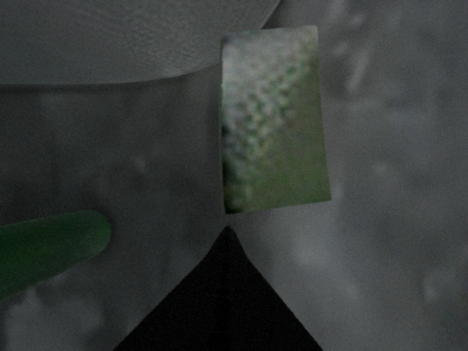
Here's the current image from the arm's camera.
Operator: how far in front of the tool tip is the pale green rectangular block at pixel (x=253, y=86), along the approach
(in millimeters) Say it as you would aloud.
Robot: Twenty-nine millimetres.
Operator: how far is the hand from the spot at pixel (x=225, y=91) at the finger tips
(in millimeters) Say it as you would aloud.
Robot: Eighty-eight millimetres.
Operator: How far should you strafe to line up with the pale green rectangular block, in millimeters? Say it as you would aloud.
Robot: Fifteen millimetres to the right.
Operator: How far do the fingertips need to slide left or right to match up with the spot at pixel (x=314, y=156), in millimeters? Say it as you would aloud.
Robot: Fifty millimetres to the right.
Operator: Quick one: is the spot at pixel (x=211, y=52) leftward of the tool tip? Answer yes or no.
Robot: Yes.
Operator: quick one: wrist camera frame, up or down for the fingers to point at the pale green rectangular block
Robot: Up.
